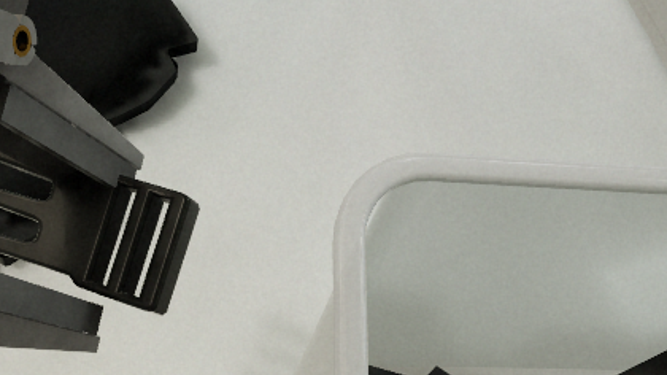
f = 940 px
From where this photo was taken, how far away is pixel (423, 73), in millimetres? 485 millimeters.
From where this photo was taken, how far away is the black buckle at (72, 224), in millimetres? 235 millimeters.
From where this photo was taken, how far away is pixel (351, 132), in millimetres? 462 millimeters.
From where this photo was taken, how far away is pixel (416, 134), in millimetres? 468 millimeters.
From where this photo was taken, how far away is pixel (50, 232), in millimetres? 236 millimeters.
